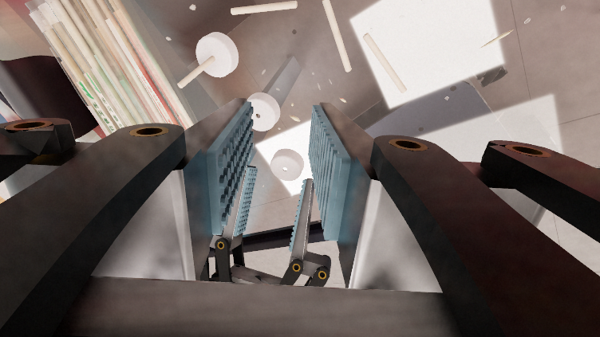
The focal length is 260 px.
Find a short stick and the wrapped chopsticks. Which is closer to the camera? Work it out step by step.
Short stick: at (395, 77), depth ~ 17.2 cm
Wrapped chopsticks: at (102, 69), depth ~ 22.7 cm
Depths: 17.2 < 22.7
Closer: short stick
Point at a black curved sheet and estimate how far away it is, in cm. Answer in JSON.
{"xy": [43, 80], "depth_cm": 24.5}
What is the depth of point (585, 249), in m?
1.087
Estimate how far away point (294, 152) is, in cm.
23.6
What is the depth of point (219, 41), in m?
0.185
